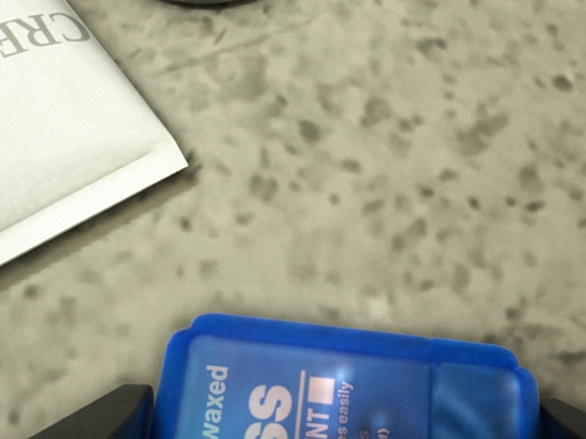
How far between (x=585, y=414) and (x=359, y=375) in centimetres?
3.0

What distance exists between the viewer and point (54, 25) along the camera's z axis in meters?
0.124

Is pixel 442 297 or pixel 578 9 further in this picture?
pixel 578 9

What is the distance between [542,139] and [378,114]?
0.100ft

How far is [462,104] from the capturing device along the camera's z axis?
0.141 meters

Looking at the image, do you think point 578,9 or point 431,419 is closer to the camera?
point 431,419

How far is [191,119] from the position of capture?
0.450 ft

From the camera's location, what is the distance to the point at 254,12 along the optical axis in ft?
0.487

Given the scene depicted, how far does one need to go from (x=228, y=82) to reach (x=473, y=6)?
0.053 m

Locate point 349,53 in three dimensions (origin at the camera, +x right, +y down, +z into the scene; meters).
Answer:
(0.011, -0.032, 0.145)

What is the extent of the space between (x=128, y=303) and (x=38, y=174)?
0.99 inches

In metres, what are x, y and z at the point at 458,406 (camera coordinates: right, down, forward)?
(0.022, 0.024, 0.098)

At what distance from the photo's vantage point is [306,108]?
13.9 centimetres

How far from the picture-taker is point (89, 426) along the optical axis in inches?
3.38

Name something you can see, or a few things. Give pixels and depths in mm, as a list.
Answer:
- white tube (18, 153): 116 mm

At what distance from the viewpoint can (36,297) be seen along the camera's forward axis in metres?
0.121

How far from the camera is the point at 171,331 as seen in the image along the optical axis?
0.120m

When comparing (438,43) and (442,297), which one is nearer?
(442,297)
